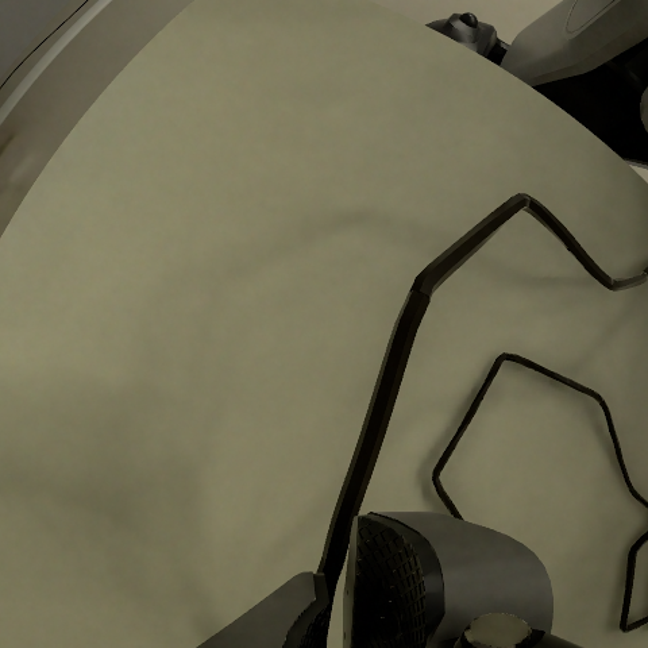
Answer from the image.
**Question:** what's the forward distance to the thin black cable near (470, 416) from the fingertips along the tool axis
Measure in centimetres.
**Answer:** around 5.5 centimetres

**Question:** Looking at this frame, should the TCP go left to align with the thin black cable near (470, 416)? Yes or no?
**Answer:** no

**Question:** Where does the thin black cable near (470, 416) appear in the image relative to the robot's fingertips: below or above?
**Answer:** above

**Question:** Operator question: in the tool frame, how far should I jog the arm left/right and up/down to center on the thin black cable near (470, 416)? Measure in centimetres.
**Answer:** right: 5.7 centimetres and up: 3.2 centimetres

